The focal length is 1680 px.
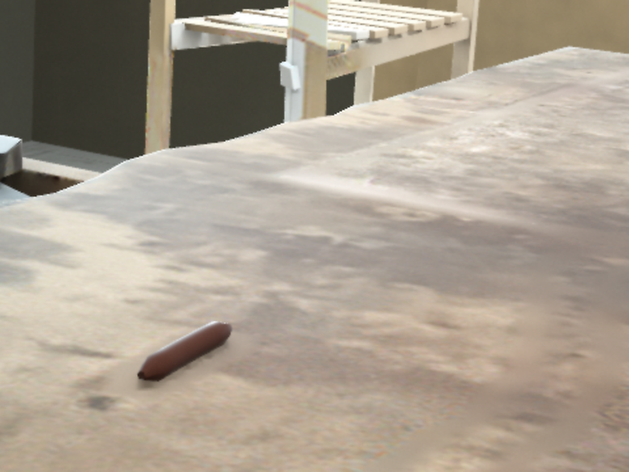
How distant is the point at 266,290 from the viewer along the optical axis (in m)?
0.35

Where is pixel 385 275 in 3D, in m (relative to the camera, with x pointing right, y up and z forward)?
(0.016, -0.009, 0.368)

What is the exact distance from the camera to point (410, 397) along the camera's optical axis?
0.29 meters

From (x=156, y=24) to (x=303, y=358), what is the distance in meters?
2.04

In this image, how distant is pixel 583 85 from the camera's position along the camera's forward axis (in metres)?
0.65

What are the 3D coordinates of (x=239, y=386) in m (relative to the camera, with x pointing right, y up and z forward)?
(-0.013, -0.026, 0.293)

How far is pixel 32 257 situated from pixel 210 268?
0.04m

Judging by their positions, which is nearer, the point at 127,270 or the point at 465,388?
the point at 465,388

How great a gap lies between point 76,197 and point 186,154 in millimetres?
65

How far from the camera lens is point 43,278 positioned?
34.9cm

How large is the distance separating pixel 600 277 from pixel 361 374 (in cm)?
9.5

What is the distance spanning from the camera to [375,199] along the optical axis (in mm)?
438

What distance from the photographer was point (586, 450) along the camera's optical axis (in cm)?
27.5

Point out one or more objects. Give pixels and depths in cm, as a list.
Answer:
- wooden slatted stool [317, 30]: 224.0 cm
- dark block [0, 156]: 58.0 cm
- thin reddish-brown stick [209, 338]: 30.7 cm

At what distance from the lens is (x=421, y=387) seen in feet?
0.98

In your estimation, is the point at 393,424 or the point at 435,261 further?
the point at 435,261

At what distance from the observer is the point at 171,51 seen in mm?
2334
